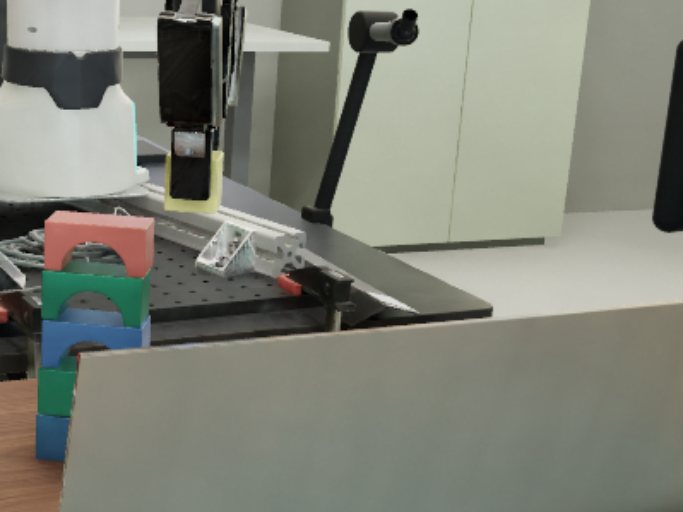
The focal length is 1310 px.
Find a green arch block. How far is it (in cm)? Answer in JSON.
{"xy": [117, 279], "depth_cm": 75.7}
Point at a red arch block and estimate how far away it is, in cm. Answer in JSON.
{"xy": [59, 245], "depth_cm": 76.0}
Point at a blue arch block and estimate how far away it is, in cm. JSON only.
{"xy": [112, 338], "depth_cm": 76.6}
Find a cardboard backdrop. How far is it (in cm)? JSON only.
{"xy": [156, 495], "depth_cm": 54.6}
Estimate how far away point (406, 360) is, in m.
0.56
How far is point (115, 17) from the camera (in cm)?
128.5
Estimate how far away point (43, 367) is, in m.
0.78
